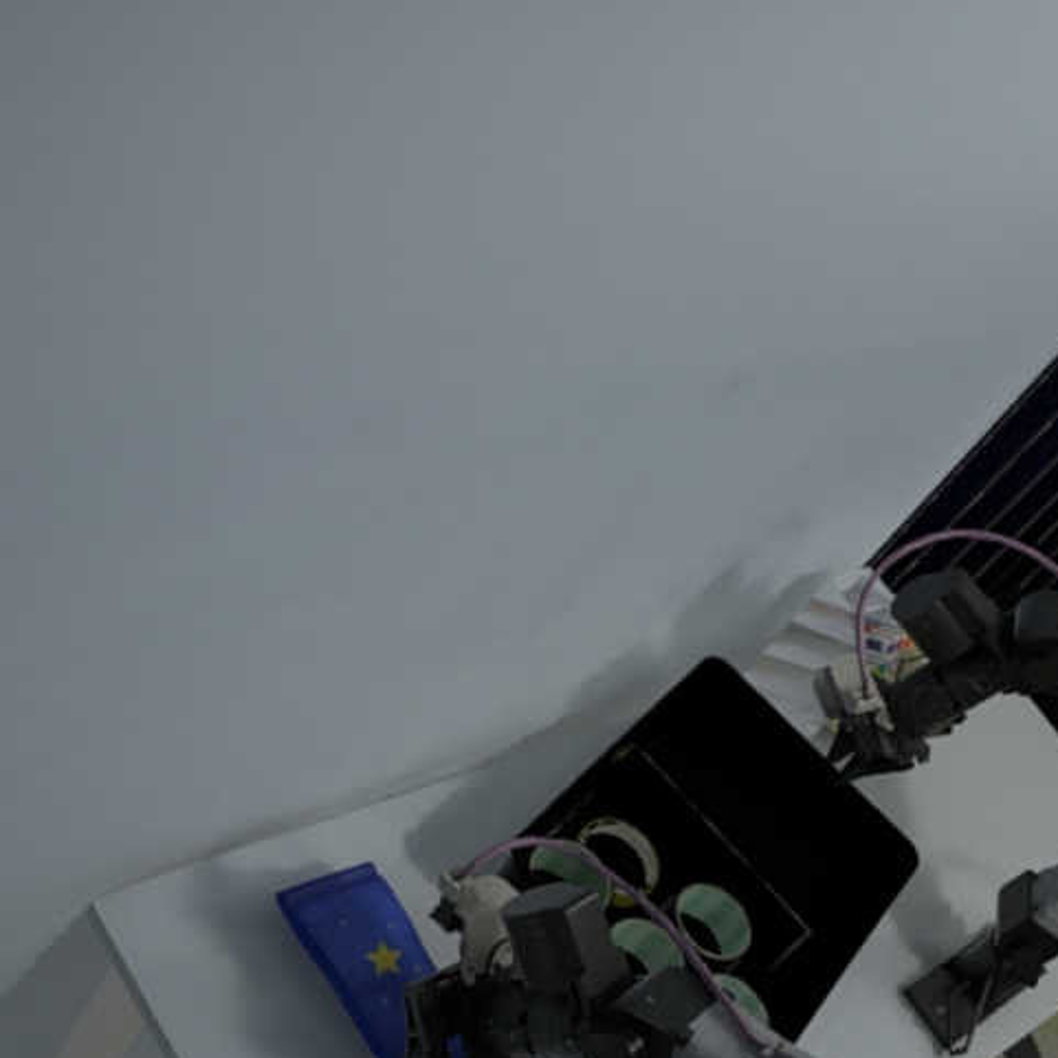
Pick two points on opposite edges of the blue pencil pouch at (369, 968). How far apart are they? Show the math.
Actual size ≈ 8.5 cm
Edges: (334, 992), (418, 937)
Apparent size = sqrt((418 - 334)^2 + (992 - 937)^2) = 100 px
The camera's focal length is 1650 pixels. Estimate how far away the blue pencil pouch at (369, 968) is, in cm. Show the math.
Depth = focal length * actual size / apparent size = 1650 * 8.5 / 100 = 140.2 cm
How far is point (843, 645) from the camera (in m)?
1.739
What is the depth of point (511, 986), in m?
1.235
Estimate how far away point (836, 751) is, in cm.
157.0
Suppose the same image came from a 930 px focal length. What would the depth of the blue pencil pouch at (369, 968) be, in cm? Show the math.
Depth = focal length * actual size / apparent size = 930 * 8.5 / 100 = 79.0 cm
